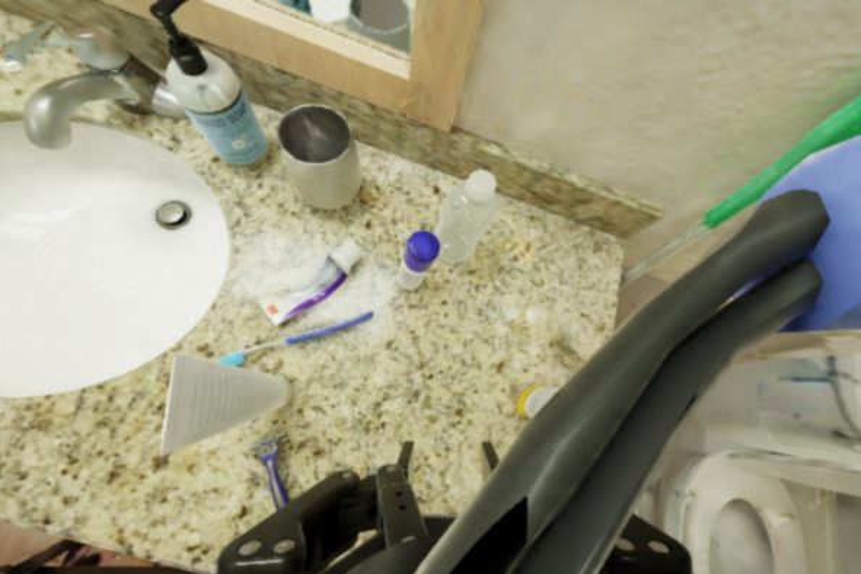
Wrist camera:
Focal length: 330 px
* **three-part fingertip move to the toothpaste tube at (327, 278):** 14.9cm to the left, 13.4cm up and 21.1cm forward
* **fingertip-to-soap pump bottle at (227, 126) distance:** 42.2cm
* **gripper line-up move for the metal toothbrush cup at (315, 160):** 17.6cm to the left and 29.9cm up
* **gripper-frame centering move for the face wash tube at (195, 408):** 17.1cm to the left and 2.1cm up
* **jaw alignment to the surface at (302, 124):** 16.8cm to the left and 31.2cm up
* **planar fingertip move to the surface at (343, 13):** 10.4cm to the left and 39.3cm up
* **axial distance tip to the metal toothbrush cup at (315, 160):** 22.9cm
